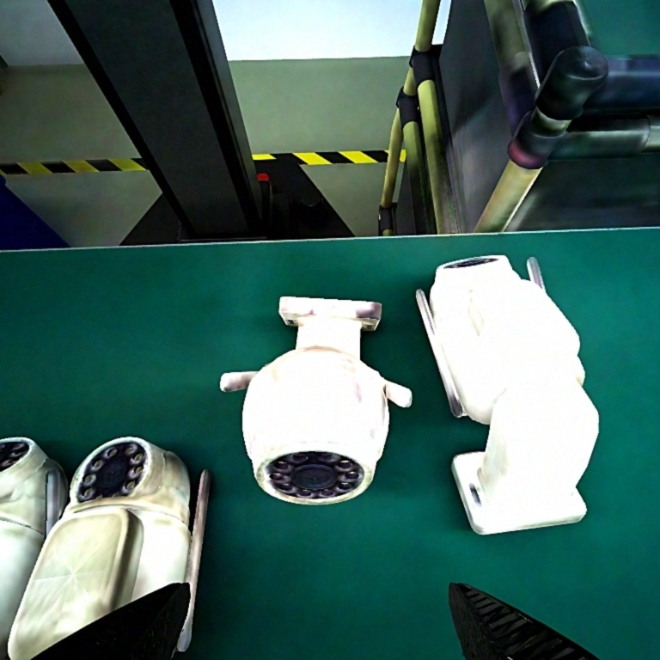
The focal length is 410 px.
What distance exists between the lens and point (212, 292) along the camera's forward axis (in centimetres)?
40.6

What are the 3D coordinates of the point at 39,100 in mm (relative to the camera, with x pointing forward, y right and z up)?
(1452, -1022, 807)

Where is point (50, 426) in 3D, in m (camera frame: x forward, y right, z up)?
(0.364, -0.247, -0.085)

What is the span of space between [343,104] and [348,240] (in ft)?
3.995

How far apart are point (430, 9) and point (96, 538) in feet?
2.608

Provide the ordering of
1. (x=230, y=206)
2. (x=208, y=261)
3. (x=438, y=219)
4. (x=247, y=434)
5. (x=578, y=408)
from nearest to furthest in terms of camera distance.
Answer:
(x=247, y=434) < (x=578, y=408) < (x=208, y=261) < (x=438, y=219) < (x=230, y=206)

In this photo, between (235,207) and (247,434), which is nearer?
(247,434)

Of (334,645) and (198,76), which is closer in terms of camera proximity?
(334,645)

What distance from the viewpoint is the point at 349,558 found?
0.326 m

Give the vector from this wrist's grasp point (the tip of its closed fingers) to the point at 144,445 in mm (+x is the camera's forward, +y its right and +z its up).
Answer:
(133, -130, 9)

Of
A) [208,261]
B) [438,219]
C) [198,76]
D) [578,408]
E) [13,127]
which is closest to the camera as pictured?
[578,408]

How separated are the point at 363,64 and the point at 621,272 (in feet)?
4.660

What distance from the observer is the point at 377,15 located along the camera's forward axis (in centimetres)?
157.8

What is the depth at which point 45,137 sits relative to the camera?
139.6 cm

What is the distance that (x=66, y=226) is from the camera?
1273mm

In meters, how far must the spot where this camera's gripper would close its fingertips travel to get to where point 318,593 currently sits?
0.189

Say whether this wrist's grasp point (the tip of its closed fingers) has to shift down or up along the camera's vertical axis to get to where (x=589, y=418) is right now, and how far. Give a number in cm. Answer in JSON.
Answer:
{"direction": "up", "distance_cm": 3.8}

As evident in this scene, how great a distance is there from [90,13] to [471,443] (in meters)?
0.565

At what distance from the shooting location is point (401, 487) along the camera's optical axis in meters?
0.343

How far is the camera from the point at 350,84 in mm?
1459

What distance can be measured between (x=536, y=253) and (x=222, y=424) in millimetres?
348

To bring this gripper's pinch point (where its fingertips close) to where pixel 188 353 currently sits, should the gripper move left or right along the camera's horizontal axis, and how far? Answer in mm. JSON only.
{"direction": "left", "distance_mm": 128}

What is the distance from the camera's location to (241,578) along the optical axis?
1.058ft

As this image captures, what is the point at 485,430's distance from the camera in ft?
1.175

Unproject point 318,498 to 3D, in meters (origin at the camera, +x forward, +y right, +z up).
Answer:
(0.215, -0.006, -0.088)

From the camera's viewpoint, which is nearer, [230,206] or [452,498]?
[452,498]

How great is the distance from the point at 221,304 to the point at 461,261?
231 mm
